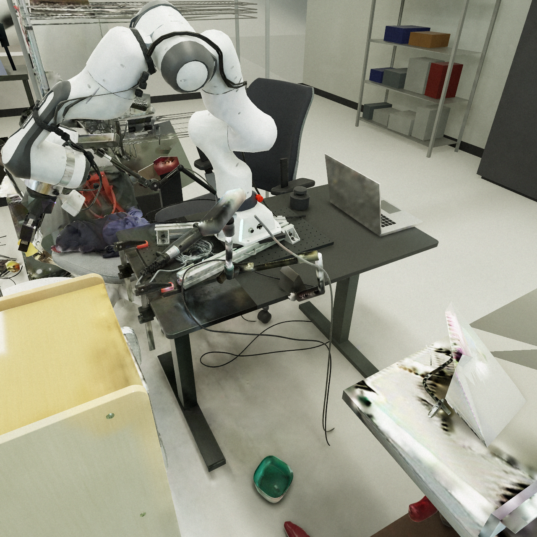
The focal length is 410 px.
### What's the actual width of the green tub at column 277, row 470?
0.13 m

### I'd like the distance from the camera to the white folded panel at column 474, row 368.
0.79 m

